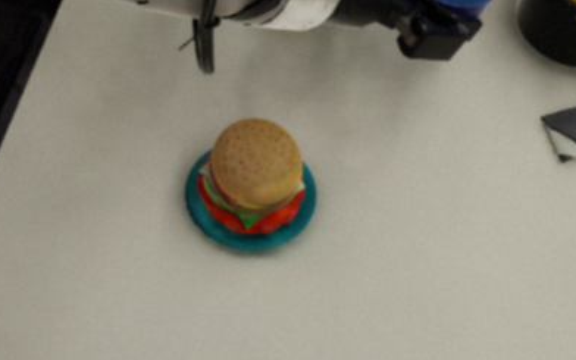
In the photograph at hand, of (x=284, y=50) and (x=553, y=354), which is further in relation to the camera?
(x=284, y=50)

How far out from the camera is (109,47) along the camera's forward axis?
805 mm

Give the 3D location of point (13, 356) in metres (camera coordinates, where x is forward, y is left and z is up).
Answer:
(0.646, 0.180, -0.116)

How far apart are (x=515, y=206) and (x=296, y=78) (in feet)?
0.697

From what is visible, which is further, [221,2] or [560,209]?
[560,209]

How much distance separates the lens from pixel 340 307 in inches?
27.38

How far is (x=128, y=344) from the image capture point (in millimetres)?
660

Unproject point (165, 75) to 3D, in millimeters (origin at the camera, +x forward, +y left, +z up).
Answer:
(796, 101, 86)

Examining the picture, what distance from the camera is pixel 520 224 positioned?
757 mm

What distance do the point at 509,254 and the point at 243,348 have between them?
0.224 m

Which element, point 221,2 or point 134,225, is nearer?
point 221,2

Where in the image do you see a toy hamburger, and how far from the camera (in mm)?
(259, 156), 675 mm

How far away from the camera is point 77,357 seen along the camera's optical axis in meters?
0.651

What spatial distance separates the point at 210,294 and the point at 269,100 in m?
0.186

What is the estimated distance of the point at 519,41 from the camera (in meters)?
0.874

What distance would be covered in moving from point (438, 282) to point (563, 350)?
4.11 inches

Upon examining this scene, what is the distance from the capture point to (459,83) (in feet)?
2.738

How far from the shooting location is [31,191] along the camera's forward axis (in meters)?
0.718
